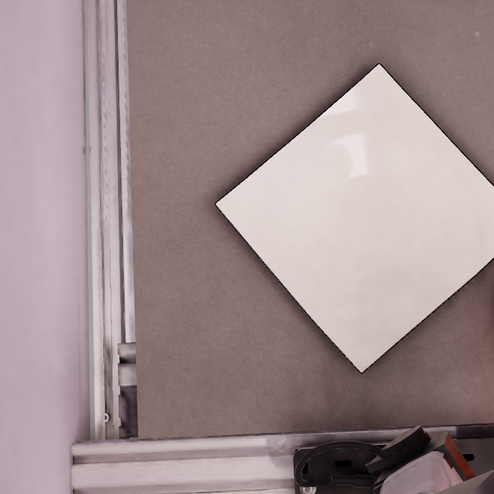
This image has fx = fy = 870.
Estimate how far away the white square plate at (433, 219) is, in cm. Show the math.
Real size ~ 21.2 cm
Opposite edges: (300, 131), (446, 301)
Size in the image = sqrt((446 - 300)**2 + (301 - 131)**2) = 224 px
Distance = focal length * real size / size in the image = 870 * 21.2 / 224 = 82.3 cm
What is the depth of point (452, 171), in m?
0.821
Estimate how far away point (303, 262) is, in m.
0.818
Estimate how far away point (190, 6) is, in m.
0.873
